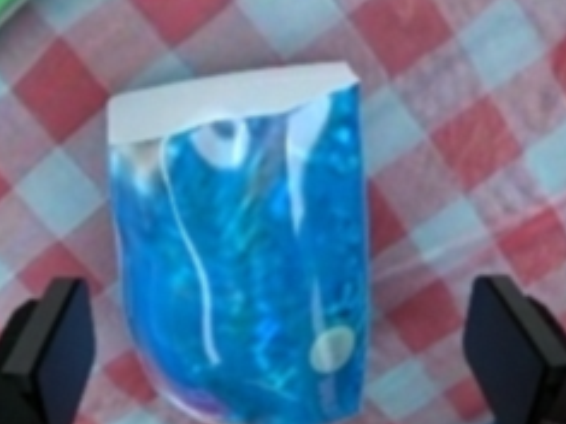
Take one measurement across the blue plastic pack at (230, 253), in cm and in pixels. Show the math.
Actual size ≈ 8.9 cm
Edges: (118, 259), (368, 246)
Size in pixels = √((368 − 118)² + (259 − 246)²) = 250 px
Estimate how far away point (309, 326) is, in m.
0.199
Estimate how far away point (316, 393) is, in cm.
21.1
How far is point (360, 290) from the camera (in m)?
0.204
